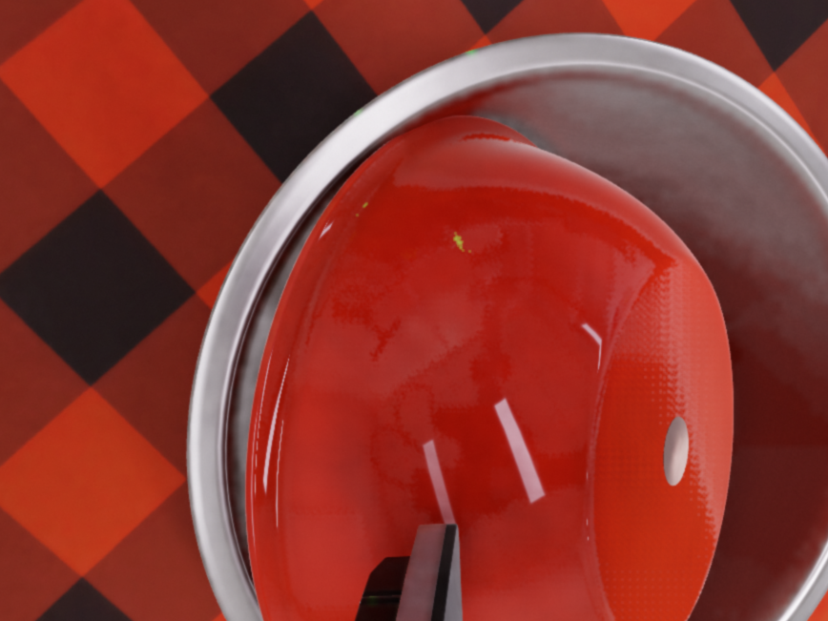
**Question:** By how much, and which way, is pixel (600, 562) off to the side of the gripper? I need it in centimetres.
**Answer:** Left by 1.7 centimetres

**Question:** which one closer to gripper, pixel (36, 596) or pixel (577, 403)?
**Answer:** Pixel (577, 403)

**Question:** How big a vertical shift, in the gripper's frame, aims the gripper at pixel (600, 562)? I need it in centimetres.
**Answer:** Down by 1.2 centimetres

